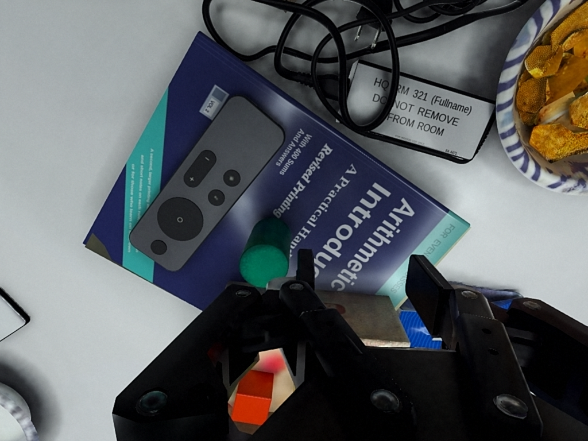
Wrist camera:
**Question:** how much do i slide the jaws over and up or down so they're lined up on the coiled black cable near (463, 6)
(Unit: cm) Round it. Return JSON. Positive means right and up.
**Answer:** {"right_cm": 9, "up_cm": 15}

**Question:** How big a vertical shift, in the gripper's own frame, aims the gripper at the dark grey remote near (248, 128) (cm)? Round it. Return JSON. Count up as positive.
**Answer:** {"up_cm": 6}

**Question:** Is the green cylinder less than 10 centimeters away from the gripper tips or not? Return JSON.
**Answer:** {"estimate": true}

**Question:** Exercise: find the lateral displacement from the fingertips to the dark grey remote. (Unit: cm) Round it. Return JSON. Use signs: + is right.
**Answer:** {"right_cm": -6}

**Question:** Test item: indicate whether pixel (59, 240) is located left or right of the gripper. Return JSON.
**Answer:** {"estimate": "left"}

